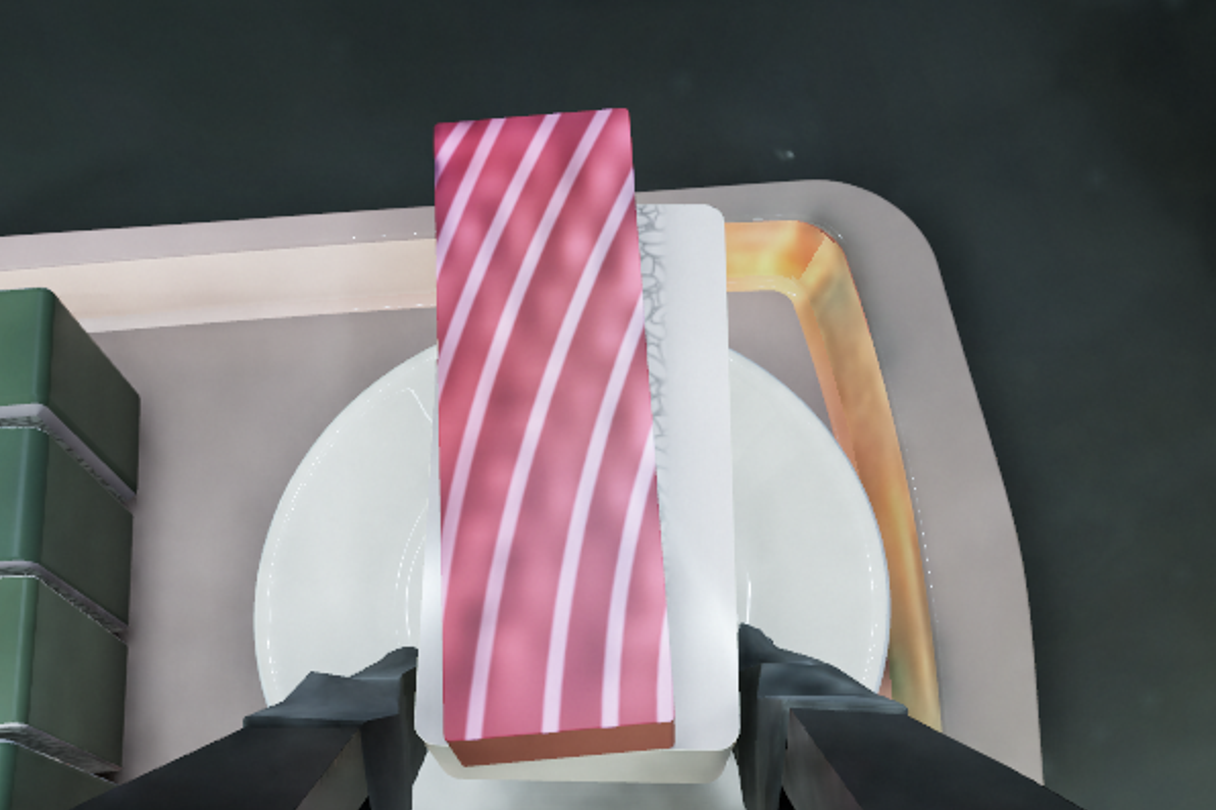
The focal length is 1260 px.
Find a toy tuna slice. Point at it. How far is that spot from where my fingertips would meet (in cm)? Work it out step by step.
Where the fingertips would meet: at (582, 664), depth ≈ 16.1 cm
Toy tuna slice: at (539, 611), depth ≈ 13.1 cm
Forward = object depth - fingertip depth = 13.1 - 16.1 = -3.0 cm
Right of the fingertips ≈ -0.4 cm
Down from the fingertips ≈ -0.7 cm
Distance = √(forward² + right² + down²) = √((-3.0)² + (-0.4)² + (-0.7)²) = 3.1 cm
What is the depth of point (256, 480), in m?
0.215
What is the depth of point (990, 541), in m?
0.198
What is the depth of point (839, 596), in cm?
19.7
